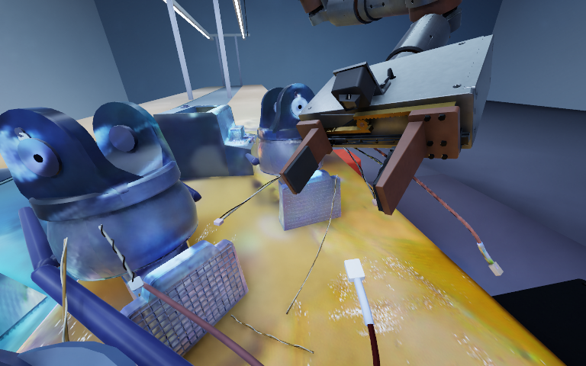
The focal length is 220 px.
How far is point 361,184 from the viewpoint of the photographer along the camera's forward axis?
17.37 inches

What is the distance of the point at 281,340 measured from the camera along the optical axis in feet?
0.61

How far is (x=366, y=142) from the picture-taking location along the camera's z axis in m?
0.20

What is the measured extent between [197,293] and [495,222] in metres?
1.93

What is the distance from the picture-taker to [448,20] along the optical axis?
26.1cm

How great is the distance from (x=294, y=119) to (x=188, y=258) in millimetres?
228

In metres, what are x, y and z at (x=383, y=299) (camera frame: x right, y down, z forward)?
(0.090, 0.116, 0.218)

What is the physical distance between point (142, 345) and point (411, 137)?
18.4 centimetres

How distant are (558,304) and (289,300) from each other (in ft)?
2.59

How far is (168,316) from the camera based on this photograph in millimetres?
162

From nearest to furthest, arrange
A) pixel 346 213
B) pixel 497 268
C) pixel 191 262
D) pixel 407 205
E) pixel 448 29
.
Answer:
pixel 191 262, pixel 497 268, pixel 448 29, pixel 346 213, pixel 407 205

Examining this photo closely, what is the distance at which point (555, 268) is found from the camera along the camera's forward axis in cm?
111.6

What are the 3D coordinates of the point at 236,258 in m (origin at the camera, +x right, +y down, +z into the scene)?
(-0.054, 0.072, 0.209)

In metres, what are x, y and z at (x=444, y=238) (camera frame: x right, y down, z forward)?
(0.927, 0.339, 1.342)

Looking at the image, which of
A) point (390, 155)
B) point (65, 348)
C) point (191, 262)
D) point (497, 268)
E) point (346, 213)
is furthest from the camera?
point (346, 213)

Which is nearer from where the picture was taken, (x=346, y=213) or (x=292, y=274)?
(x=292, y=274)

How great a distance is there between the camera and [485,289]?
40.34 inches

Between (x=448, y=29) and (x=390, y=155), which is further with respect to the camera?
(x=448, y=29)

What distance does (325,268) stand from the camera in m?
0.25

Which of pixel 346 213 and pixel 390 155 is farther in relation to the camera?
pixel 346 213

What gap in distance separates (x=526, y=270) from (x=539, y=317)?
0.83 m

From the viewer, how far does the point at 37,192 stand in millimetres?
158

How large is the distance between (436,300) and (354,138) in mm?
178
